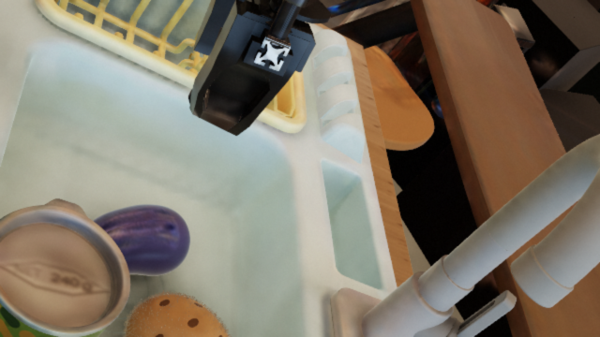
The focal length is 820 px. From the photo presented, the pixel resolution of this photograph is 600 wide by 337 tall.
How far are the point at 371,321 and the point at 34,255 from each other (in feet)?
0.57

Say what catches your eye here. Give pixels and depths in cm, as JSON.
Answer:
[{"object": "grey faucet", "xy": [577, 239], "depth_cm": 28.9}, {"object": "yellow dish rack", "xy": [74, 27], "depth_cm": 45.7}]

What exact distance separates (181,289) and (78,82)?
0.13 meters

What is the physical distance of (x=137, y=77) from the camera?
474 mm

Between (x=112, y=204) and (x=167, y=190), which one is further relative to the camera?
(x=167, y=190)

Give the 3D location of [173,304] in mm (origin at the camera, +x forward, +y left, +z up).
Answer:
(413, 63, -69)

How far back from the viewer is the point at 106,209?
1.548ft

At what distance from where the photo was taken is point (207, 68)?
297 mm

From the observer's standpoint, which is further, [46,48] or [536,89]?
[536,89]

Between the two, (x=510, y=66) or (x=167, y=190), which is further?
(x=510, y=66)

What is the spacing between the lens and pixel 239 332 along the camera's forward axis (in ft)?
1.52

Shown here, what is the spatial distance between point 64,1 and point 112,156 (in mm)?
126

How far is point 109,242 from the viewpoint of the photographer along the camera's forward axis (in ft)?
1.22

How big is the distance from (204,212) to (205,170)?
27 mm

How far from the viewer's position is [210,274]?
1.594 ft

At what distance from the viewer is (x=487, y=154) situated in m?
0.65

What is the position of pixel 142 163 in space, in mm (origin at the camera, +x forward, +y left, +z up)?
(507, 97, 3)

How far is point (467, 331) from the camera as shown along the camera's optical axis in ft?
1.34
